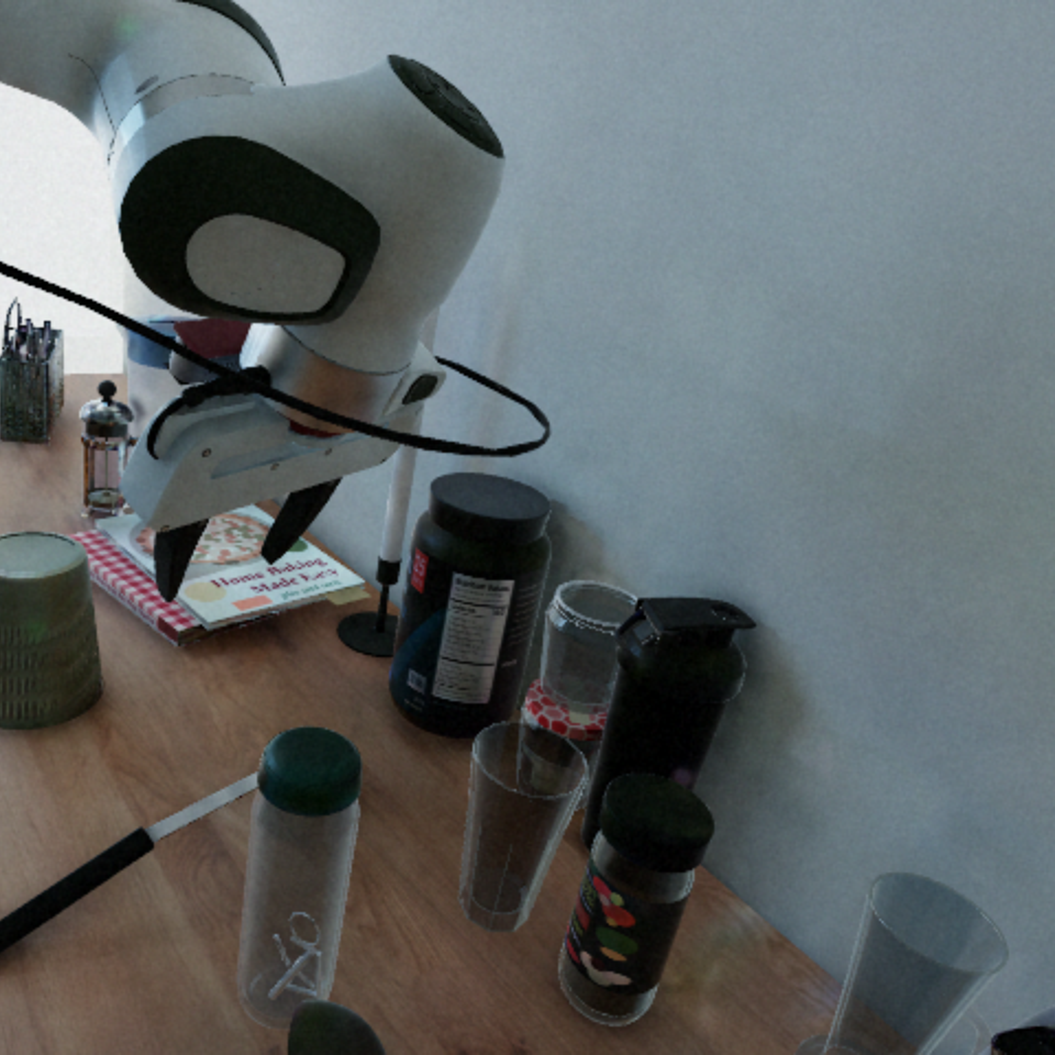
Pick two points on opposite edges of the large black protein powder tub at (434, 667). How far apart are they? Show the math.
Real size: about 12.6 cm
Opposite edges: (398, 617), (531, 640)
Size in pixels = sqrt((531 - 398)^2 + (640 - 617)^2) = 135 px
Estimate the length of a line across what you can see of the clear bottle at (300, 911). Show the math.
Real size: about 5.8 cm
Opposite edges: (244, 906), (342, 915)
Size in pixels = sqrt((342 - 244)^2 + (915 - 906)^2) = 98 px
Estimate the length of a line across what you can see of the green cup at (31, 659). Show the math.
Real size: about 17.5 cm
Opposite edges: (31, 531), (31, 729)
Size in pixels = 729 - 531 = 198 px
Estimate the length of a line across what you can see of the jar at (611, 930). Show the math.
Real size: about 6.5 cm
Opposite edges: (569, 916), (670, 950)
Size in pixels = sqrt((670 - 569)^2 + (950 - 916)^2) = 107 px
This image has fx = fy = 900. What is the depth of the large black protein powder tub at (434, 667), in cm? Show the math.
Depth = focal length * real size / size in pixels = 900 * 12.6 / 135 = 84.0 cm
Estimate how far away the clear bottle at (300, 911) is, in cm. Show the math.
Depth = focal length * real size / size in pixels = 900 * 5.8 / 98 = 53.3 cm
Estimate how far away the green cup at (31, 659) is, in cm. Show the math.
Depth = focal length * real size / size in pixels = 900 * 17.5 / 198 = 79.5 cm
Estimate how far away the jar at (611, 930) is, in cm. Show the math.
Depth = focal length * real size / size in pixels = 900 * 6.5 / 107 = 54.7 cm
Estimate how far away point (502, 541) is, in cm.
78.3
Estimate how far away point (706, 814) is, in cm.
56.1
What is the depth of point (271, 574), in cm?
104.9
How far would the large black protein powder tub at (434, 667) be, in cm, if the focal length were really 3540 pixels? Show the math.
Depth = focal length * real size / size in pixels = 3540 * 12.6 / 135 = 330.4 cm
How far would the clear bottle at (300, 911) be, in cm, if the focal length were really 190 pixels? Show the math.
Depth = focal length * real size / size in pixels = 190 * 5.8 / 98 = 11.2 cm
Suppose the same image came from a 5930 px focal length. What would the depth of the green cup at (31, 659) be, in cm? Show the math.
Depth = focal length * real size / size in pixels = 5930 * 17.5 / 198 = 524.1 cm
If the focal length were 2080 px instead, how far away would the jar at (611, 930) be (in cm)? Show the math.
Depth = focal length * real size / size in pixels = 2080 * 6.5 / 107 = 126.4 cm
